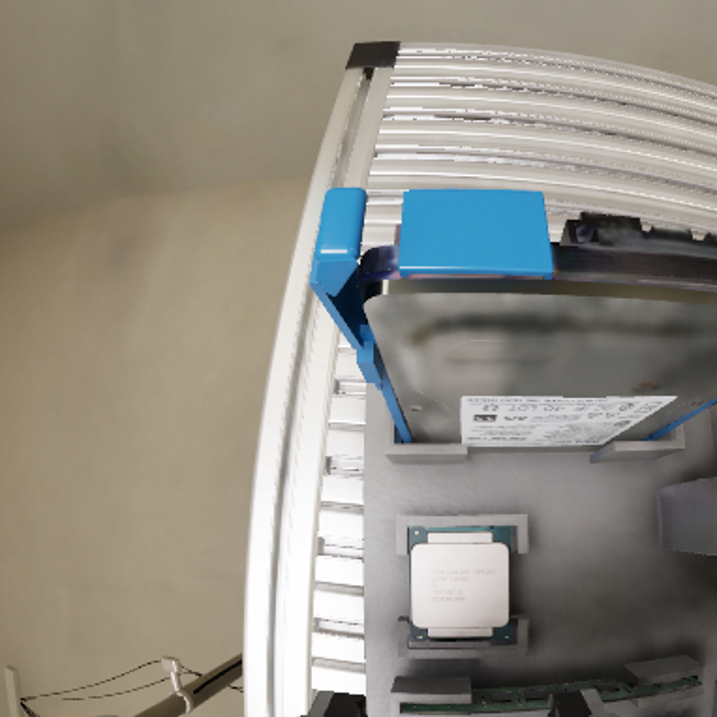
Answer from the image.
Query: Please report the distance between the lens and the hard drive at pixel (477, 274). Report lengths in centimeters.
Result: I'd estimate 7.7 cm.
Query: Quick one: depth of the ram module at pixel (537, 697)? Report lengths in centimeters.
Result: That's 14.9 cm.
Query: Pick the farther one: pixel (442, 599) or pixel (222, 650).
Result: Looks like pixel (222, 650).
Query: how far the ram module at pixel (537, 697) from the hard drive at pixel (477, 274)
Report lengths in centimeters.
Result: 18.0 cm
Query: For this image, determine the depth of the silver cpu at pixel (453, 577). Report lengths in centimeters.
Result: That's 18.0 cm.
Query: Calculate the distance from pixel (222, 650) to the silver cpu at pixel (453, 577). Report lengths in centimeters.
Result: Approximately 110.9 cm.
